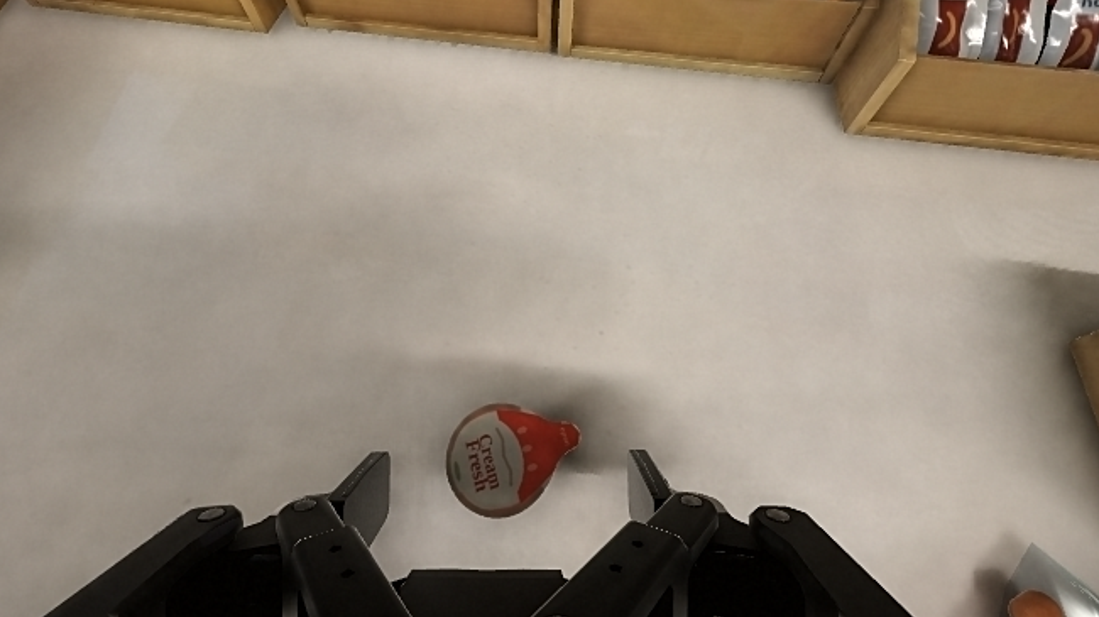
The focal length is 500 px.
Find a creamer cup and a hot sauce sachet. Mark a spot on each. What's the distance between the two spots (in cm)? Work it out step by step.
Creamer cup: at (503, 465), depth ≈ 16.3 cm
Hot sauce sachet: at (1089, 27), depth ≈ 24.0 cm
Gap across the image ≈ 32.8 cm
Depth gap = 24.0 - 16.3 = 7.7 cm
Distance = √(gap across the image² + depth gap²) = √(32.8² + 7.7²) = 33.7 cm
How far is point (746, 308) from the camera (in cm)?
22.3
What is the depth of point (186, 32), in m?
0.317
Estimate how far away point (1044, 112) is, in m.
0.253
